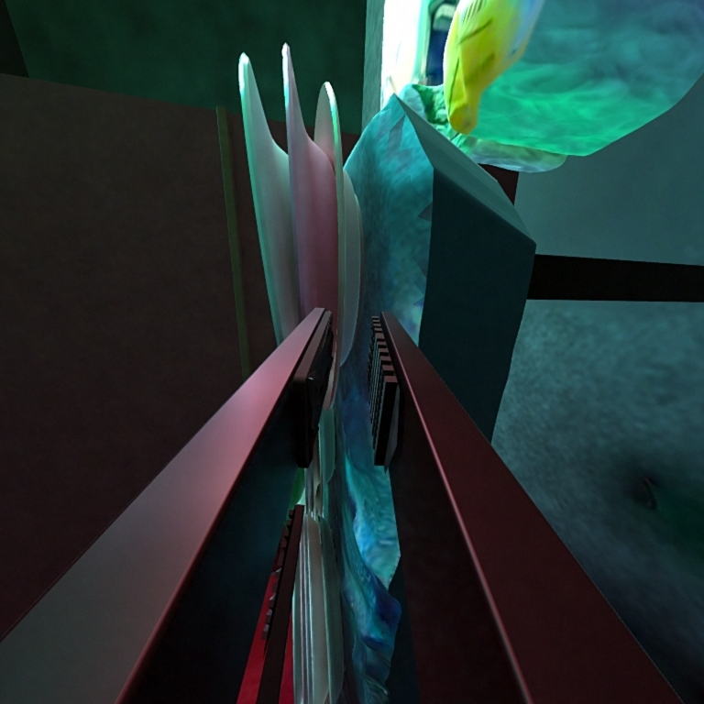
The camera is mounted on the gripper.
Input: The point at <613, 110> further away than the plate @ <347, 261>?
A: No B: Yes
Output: B: Yes
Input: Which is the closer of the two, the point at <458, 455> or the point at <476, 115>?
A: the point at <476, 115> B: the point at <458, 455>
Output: B: the point at <458, 455>
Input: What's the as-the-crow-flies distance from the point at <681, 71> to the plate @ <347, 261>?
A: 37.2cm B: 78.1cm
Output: B: 78.1cm
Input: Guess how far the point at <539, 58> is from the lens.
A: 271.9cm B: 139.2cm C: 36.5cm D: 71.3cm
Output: C: 36.5cm
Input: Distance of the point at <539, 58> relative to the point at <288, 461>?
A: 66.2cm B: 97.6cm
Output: A: 66.2cm
